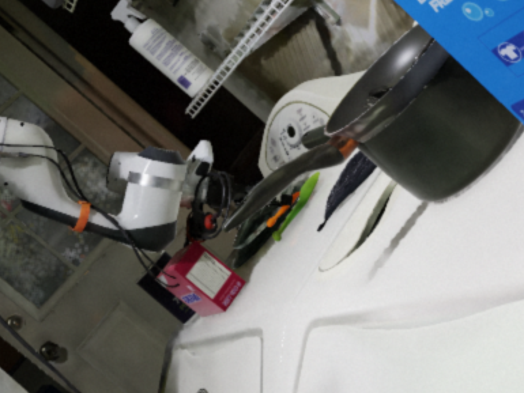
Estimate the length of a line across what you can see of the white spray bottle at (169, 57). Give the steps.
Physical span ≈ 7.8 cm
Edge pixels: (159, 70), (180, 45)
Span in the image = √((180 − 159)² + (70 − 45)²) = 33 px
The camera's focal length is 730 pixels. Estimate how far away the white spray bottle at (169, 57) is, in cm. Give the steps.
Depth = focal length × physical span ÷ span in the image = 730 × 7.8 ÷ 33 = 172.5 cm
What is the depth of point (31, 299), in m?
2.521
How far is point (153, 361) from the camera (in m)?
2.616
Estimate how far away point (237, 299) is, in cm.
130.8
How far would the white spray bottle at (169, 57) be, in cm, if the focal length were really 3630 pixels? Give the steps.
Depth = focal length × physical span ÷ span in the image = 3630 × 7.8 ÷ 33 = 858.0 cm
